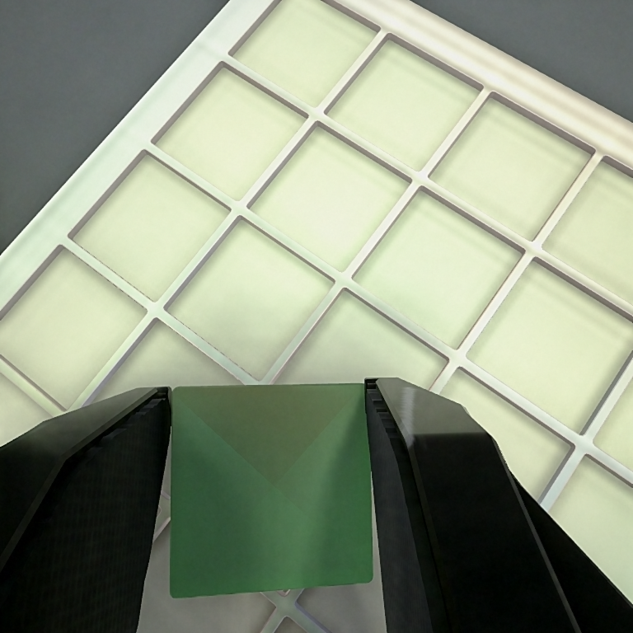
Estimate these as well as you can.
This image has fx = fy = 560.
Q1. Check which of point (335, 331) and the green tile near (278, 499) is farther from the camera.
a) point (335, 331)
b) the green tile near (278, 499)
A1. a

Q2. What distance separates point (269, 312) from the camera?
a) 4.9 in
b) 7.8 in
A2. a

Q3. Give the range difference of point (403, 15) relative to point (111, 597).
a) 5.5 in
b) 3.4 in
A3. b

Q4. Determine the distance from point (111, 597) to the green tile near (278, 499).
a) 0.1 in
b) 0.3 in
c) 1.0 in
d) 0.5 in
A4. c

